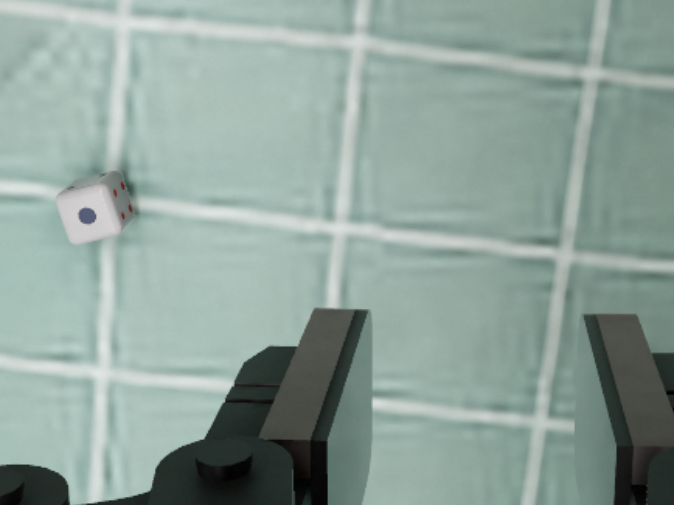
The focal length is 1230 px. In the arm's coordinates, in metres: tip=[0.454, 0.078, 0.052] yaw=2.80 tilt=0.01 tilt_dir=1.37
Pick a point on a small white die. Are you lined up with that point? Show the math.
Small white die: at (95, 199)
Where the gripper would land: (479, 163)
Error right in the image ≈ -0.076 m
Error up in the image ≈ -0.006 m
Image right, in the arm's axes = (cos(yaw), sin(yaw)) = (cos(2.80), sin(2.80)) = (-0.942, 0.335)
Image up, in the arm's axes = (-sin(yaw), cos(yaw)) = (-0.335, -0.942)
Move = error right * image right + error up * image up = -0.076 * (-0.942, 0.335) + (-0.006) * (-0.335, -0.942) = (0.074, -0.020) m
New position = tip + move = (0.454, 0.078) + (0.074, -0.020) = (0.528, 0.058) m
Distance to move = sqrt(0.074^2 + (-0.020)^2) = 0.077 m
Lined up (within 0.02 m)? 0.077 >= 0.02, so no
